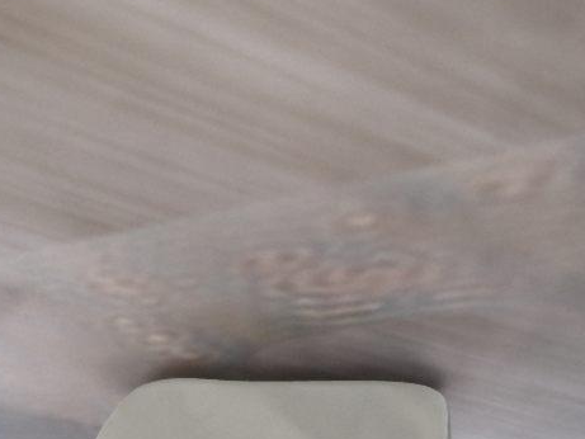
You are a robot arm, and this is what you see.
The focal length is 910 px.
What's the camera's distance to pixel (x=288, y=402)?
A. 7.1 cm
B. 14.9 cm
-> B
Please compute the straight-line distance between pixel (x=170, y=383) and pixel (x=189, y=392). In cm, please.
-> 0.4 cm
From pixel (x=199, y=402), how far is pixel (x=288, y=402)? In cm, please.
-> 1.5 cm
